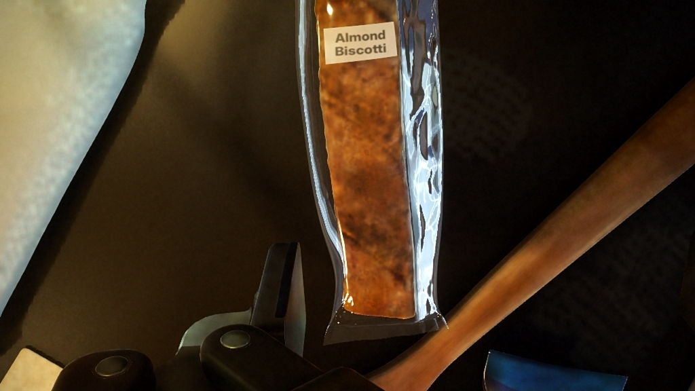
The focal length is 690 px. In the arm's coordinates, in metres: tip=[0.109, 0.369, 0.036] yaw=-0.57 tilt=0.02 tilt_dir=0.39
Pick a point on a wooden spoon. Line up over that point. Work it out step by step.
Wooden spoon: pixel (602, 212)
Spot straight below the gripper: (445, 160)
Gap right in the picture ~ 0.052 m
Gap up in the picture ~ -0.018 m
Picture right, in the arm's axes = (cos(yaw), sin(yaw)) = (cos(-0.57), sin(-0.57)) = (0.842, -0.540)
Picture up, in the arm's axes = (-sin(yaw), cos(yaw)) = (0.540, 0.842)
Move = gap right * picture right + gap up * picture up = 0.052 * (0.842, -0.540) + (-0.018) * (0.540, 0.842) = (0.034, -0.043) m
Target = tip + move = (0.109, 0.369) + (0.034, -0.043) = (0.143, 0.326) m
Length of the move = sqrt(0.034**2 + (-0.043)**2) = 0.055 m
Lined up to begin with (within 0.02 m)? 0.055 >= 0.02, so no
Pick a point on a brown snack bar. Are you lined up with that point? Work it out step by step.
Brown snack bar: pixel (371, 189)
Spot straight below the gripper: (445, 160)
Gap right in the picture ~ -0.026 m
Gap up in the picture ~ -0.002 m
Picture right, in the arm's axes = (cos(yaw), sin(yaw)) = (cos(-0.57), sin(-0.57)) = (0.842, -0.540)
Picture up, in the arm's axes = (-sin(yaw), cos(yaw)) = (0.540, 0.842)
Move = gap right * picture right + gap up * picture up = -0.026 * (0.842, -0.540) + (-0.002) * (0.540, 0.842) = (-0.023, 0.012) m
Target = tip + move = (0.109, 0.369) + (-0.023, 0.012) = (0.086, 0.381) m
Length of the move = sqrt((-0.023)**2 + 0.012**2) = 0.026 m
Lined up (within 0.02 m)? 0.026 >= 0.02, so no
